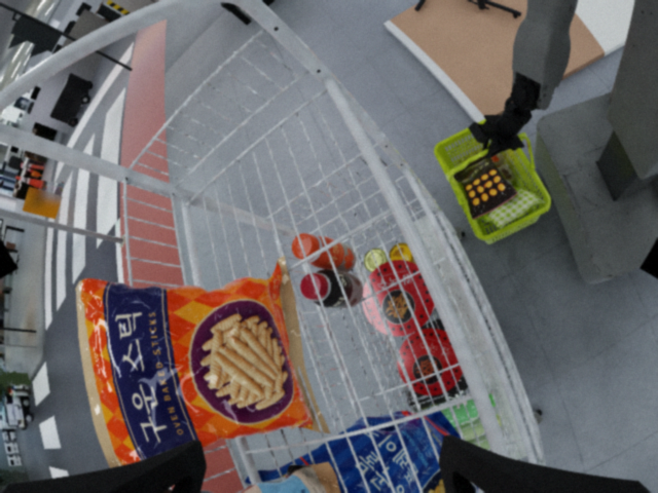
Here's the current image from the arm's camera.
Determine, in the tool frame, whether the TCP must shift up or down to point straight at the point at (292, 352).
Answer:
Down
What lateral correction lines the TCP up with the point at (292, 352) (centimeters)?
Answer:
3.1 centimeters left
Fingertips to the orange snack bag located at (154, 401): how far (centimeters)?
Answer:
16.1 centimeters
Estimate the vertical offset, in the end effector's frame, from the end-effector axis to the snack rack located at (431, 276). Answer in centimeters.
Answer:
4.3 centimeters up
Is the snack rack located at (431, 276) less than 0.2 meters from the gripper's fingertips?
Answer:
Yes
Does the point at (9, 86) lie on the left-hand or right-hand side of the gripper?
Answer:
Left
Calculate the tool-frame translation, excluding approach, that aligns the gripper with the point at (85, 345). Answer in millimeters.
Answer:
194 millimeters left, 12 millimeters down
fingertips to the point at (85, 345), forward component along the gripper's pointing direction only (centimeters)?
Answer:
10.5 centimeters
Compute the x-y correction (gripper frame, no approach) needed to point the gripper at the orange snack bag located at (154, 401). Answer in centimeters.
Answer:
12.4 centimeters left, 4.3 centimeters down
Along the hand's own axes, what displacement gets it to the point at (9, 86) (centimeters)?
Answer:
29.2 centimeters left, 21.8 centimeters up, 9.0 centimeters forward
